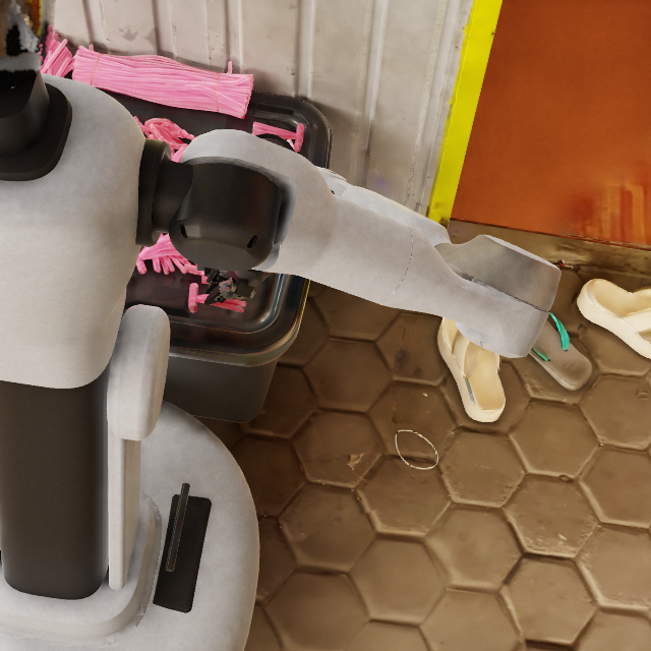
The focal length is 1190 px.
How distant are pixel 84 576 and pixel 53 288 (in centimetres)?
66.0

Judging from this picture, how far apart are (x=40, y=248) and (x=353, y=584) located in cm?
117.7

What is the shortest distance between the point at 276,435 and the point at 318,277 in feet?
3.402

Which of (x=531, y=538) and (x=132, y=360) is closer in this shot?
(x=132, y=360)

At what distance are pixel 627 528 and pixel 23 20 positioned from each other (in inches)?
61.89

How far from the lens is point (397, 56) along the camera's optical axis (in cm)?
195.2

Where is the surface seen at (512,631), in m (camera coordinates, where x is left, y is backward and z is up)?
(-0.320, -2.041, -0.524)

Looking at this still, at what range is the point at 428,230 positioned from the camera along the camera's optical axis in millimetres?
1389

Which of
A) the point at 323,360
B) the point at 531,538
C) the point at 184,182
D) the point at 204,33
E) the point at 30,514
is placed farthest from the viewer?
the point at 323,360

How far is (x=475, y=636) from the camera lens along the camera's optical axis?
2033 mm

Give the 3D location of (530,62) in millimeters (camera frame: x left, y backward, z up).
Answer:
(-453, -2630, 581)

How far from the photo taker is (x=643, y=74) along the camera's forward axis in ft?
8.659

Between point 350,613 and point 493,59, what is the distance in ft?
4.176

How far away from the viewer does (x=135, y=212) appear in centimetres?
110.1

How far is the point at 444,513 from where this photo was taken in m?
2.134

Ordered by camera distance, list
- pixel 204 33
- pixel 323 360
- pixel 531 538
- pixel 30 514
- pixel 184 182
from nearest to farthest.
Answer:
pixel 184 182
pixel 30 514
pixel 204 33
pixel 531 538
pixel 323 360

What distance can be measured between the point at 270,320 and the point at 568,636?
0.761 m

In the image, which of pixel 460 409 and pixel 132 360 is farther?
pixel 460 409

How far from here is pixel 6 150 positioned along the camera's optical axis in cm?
103.7

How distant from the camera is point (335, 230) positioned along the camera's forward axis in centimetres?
115.7

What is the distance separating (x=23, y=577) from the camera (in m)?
1.648

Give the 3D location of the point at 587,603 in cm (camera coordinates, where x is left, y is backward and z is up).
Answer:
(-45.6, -207.2, -48.4)

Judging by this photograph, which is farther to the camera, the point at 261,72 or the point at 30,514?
the point at 261,72
